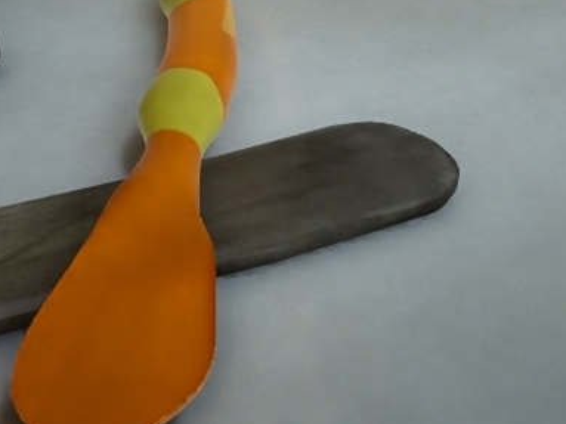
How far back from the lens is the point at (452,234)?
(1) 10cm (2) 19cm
(1) 10cm
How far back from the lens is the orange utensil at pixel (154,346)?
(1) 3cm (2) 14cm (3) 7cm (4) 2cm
(3) 7cm
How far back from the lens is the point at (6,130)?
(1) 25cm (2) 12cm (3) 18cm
(2) 12cm
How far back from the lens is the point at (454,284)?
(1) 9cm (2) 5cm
(1) 9cm
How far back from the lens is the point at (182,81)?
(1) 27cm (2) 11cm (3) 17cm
(2) 11cm
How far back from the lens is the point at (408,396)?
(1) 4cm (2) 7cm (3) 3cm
(2) 7cm
